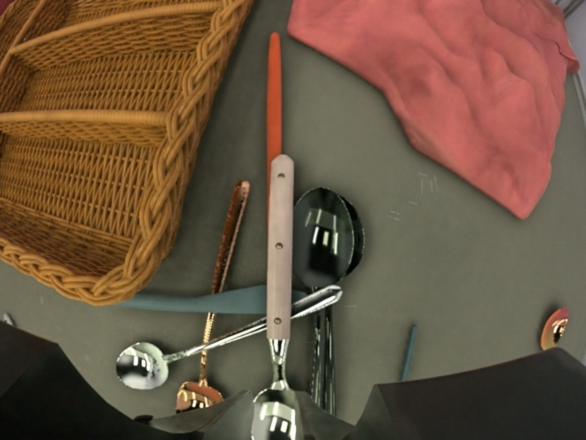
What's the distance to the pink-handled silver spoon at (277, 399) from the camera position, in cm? 15.1 cm.
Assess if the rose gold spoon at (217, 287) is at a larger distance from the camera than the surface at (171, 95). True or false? False.
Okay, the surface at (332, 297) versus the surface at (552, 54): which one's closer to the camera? The surface at (332, 297).
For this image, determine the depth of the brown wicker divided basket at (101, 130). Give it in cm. 15.9 cm.
